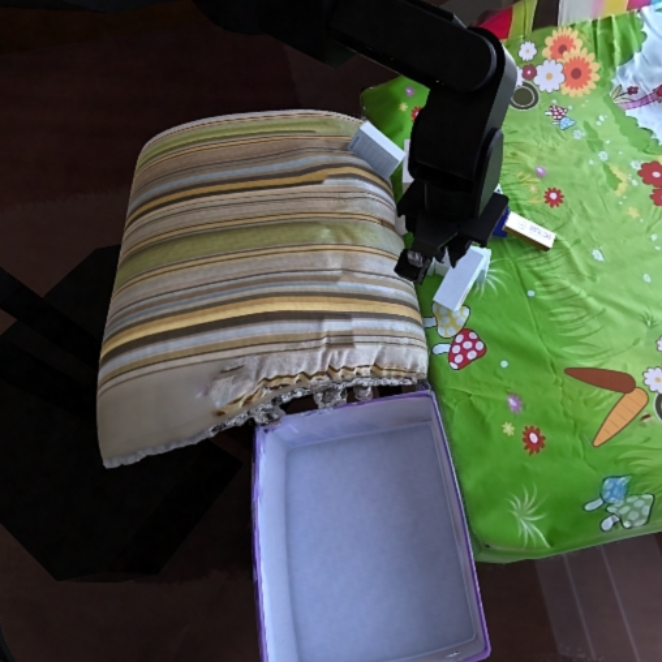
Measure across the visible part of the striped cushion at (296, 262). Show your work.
True size ~ 41.9 cm
Edge pixels: (109, 304), (402, 239)
Apparent size = sqrt((402 - 109)**2 + (304 - 239)**2) = 300 px
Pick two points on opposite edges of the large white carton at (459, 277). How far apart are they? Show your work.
True size ~ 8.5 cm
Edge pixels: (444, 306), (475, 250)
Apparent size = sqrt((475 - 444)**2 + (306 - 250)**2) = 64 px
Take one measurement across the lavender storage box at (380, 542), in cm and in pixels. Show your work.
True size ~ 26.4 cm
Edge pixels: (253, 567), (467, 526)
Apparent size = sqrt((467 - 253)**2 + (567 - 526)**2) = 218 px
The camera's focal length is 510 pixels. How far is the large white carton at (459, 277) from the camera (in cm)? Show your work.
Distance from the camera = focal length * true size / apparent size = 510 * 8.5 / 64 = 67.7 cm
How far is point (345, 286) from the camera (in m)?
0.675
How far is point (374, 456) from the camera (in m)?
0.784
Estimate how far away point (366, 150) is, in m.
0.805
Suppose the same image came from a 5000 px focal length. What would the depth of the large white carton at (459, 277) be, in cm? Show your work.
Distance from the camera = focal length * true size / apparent size = 5000 * 8.5 / 64 = 664.1 cm
